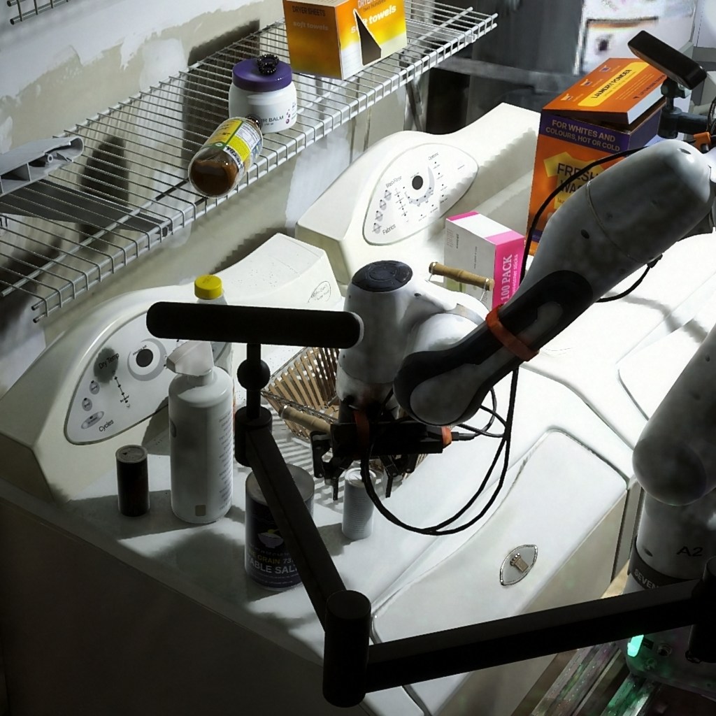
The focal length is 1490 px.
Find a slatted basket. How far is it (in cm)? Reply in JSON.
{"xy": [316, 421], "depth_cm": 194.9}
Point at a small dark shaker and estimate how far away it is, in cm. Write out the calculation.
Location: (133, 493)
Edges: (131, 444), (134, 516)
Apparent size = sqrt((134 - 131)^2 + (516 - 444)^2) = 72 px
True size: about 9.7 cm
Depth = focal length * true size / apparent size = 1490 * 9.7 / 72 = 200.7 cm
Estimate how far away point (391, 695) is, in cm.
181.4
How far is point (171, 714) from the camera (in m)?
2.04
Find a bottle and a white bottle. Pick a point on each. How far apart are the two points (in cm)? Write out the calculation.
Bottle: at (222, 177), depth: about 203.9 cm
White bottle: at (198, 445), depth: about 189.8 cm
Gap across the image: about 35.7 cm
Depth gap = 203.9 - 189.8 = 14.1 cm
Straight-line distance = sqrt(gap across the image^2 + depth gap^2) = sqrt(35.7^2 + 14.1^2) = 38.4 cm
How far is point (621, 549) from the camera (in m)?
2.32
